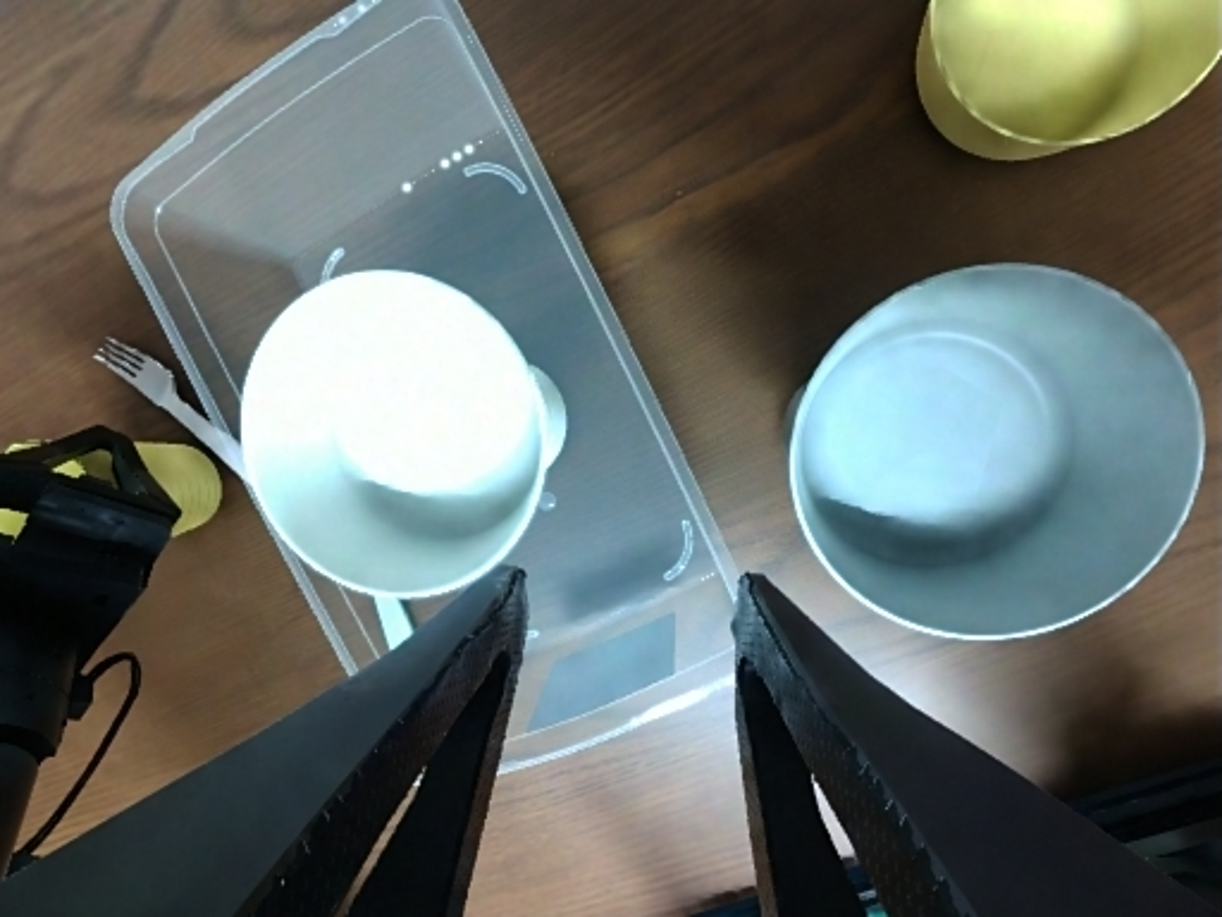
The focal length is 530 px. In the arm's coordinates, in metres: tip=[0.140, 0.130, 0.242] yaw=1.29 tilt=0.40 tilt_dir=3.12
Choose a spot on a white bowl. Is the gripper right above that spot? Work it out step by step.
White bowl: pixel (421, 388)
Going straight down, the gripper lands at: (670, 456)
Error right in the picture ≈ -0.109 m
Error up in the picture ≈ 0.036 m
Picture right, in the arm's axes = (cos(yaw), sin(yaw)) = (cos(1.29), sin(1.29)) = (0.277, 0.961)
Picture up, in the arm's axes = (-sin(yaw), cos(yaw)) = (-0.961, 0.277)
Move = error right × picture right + error up × picture up = -0.109 × (0.277, 0.961) + 0.036 × (-0.961, 0.277) = (-0.065, -0.095) m
Target = tip + move = (0.140, 0.130) + (-0.065, -0.095) = (0.075, 0.035) m
Distance to move = √((-0.065)² + (-0.095)²) = 0.115 m
Lined up (within 0.02 m)? 0.115 ≥ 0.02, so no
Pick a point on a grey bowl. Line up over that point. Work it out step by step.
Grey bowl: pixel (1070, 419)
Going straight down, the gripper lands at: (670, 456)
Error right in the picture ≈ 0.149 m
Error up in the picture ≈ 0.032 m
Picture right, in the arm's axes = (cos(yaw), sin(yaw)) = (cos(1.29), sin(1.29)) = (0.277, 0.961)
Picture up, in the arm's axes = (-sin(yaw), cos(yaw)) = (-0.961, 0.277)
Move = error right × picture right + error up × picture up = 0.149 × (0.277, 0.961) + 0.032 × (-0.961, 0.277) = (0.011, 0.152) m
Target = tip + move = (0.140, 0.130) + (0.011, 0.152) = (0.151, 0.282) m
Distance to move = √(0.011² + 0.152²) = 0.152 m
Lined up to begin with (within 0.02 m)? 0.152 ≥ 0.02, so no
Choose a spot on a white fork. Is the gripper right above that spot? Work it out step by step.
White fork: pixel (146, 378)
Going straight down, the gripper lands at: (670, 456)
Error right in the picture ≈ -0.352 m
Error up in the picture ≈ 0.036 m
Picture right, in the arm's axes = (cos(yaw), sin(yaw)) = (cos(1.29), sin(1.29)) = (0.277, 0.961)
Picture up, in the arm's axes = (-sin(yaw), cos(yaw)) = (-0.961, 0.277)
Move = error right × picture right + error up × picture up = -0.352 × (0.277, 0.961) + 0.036 × (-0.961, 0.277) = (-0.132, -0.328) m
Target = tip + move = (0.140, 0.130) + (-0.132, -0.328) = (0.008, -0.198) m
Distance to move = √((-0.132)² + (-0.328)²) = 0.354 m
Lined up (within 0.02 m)? 0.354 ≥ 0.02, so no
